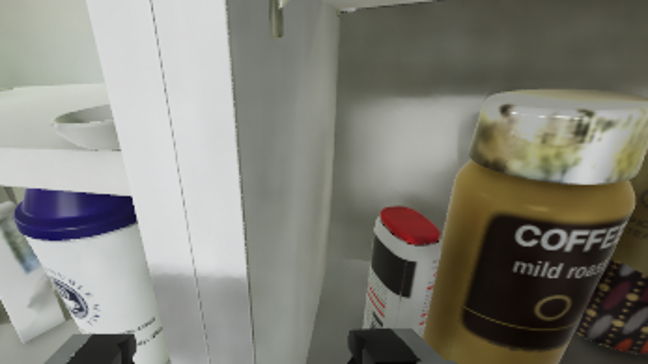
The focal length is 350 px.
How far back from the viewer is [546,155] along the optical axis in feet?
0.664

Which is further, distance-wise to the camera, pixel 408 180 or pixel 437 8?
pixel 408 180

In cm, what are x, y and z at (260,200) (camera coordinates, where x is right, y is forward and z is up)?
(-2.3, 10.6, -0.6)

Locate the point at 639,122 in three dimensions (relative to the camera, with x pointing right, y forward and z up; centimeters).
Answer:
(12.8, 19.7, 2.3)

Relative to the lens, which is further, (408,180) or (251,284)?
(408,180)

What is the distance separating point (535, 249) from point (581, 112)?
6.9 centimetres

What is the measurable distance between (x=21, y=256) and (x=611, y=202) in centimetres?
38.1

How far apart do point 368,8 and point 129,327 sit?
0.996 feet

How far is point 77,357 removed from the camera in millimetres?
59

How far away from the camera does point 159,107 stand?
8.0cm

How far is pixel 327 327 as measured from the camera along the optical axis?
0.974 ft

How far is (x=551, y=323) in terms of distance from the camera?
231mm

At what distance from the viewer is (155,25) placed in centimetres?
7.3

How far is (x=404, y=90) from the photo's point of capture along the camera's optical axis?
1.088ft

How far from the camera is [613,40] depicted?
0.312 metres

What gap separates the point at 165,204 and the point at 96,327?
0.170 meters

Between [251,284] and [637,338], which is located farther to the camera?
[637,338]
